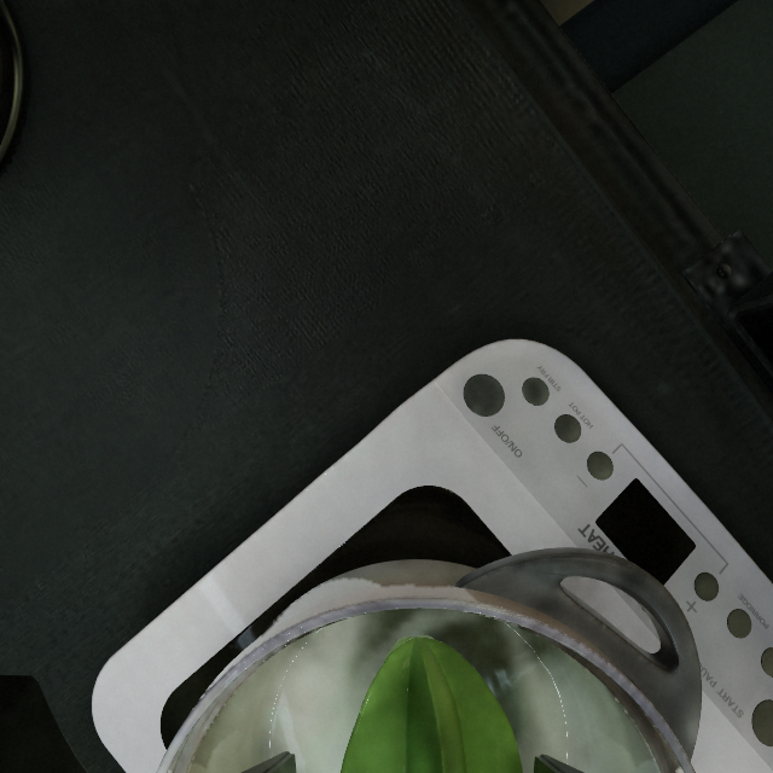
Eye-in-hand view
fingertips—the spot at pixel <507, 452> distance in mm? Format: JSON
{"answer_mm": 85}
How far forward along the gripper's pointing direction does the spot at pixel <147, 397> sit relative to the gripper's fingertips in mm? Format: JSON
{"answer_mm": 95}
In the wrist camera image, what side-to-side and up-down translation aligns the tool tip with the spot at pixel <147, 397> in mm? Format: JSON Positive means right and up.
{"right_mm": -93, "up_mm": 57}
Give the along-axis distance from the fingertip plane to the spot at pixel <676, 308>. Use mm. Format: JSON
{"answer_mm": 104}
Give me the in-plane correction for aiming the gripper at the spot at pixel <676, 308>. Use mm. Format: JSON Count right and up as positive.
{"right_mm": 91, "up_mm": 88}
